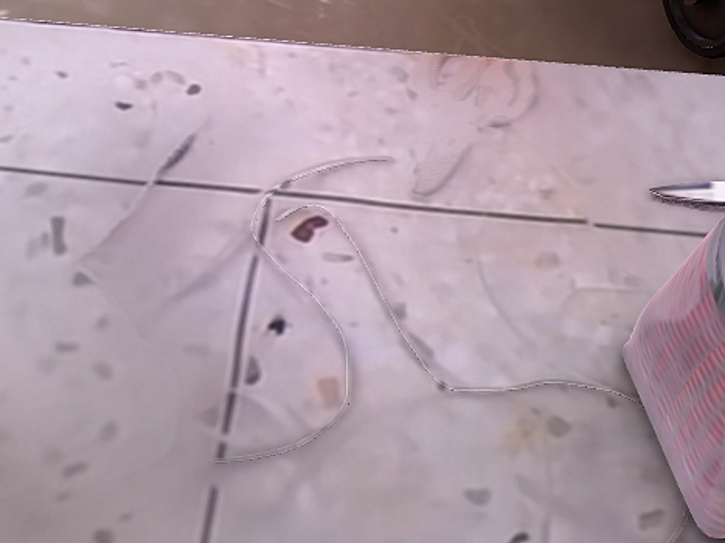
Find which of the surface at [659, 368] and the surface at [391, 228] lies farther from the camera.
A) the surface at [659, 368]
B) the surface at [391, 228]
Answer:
B
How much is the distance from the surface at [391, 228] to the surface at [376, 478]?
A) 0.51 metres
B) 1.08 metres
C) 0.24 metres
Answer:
C
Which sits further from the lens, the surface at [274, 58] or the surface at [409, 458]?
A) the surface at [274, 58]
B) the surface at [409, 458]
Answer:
A
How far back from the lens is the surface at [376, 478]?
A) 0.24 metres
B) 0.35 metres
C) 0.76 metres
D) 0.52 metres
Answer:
C
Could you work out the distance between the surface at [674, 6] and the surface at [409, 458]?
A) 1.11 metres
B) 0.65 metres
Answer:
B
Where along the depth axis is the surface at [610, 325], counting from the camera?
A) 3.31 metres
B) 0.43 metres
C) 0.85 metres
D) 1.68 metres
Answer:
C
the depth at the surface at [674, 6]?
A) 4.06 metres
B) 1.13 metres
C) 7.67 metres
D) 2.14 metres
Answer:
B
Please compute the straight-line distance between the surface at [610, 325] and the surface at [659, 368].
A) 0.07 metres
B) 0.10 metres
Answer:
B
